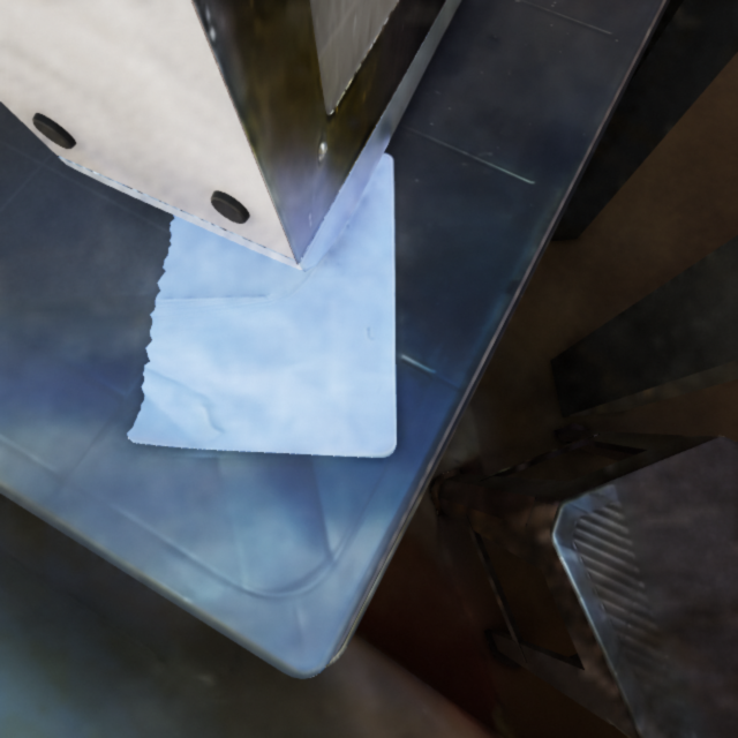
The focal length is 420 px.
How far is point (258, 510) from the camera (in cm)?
27.4
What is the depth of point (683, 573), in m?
0.489
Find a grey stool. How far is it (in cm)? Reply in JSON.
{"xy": [671, 503], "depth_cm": 50.9}
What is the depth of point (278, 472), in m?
0.280
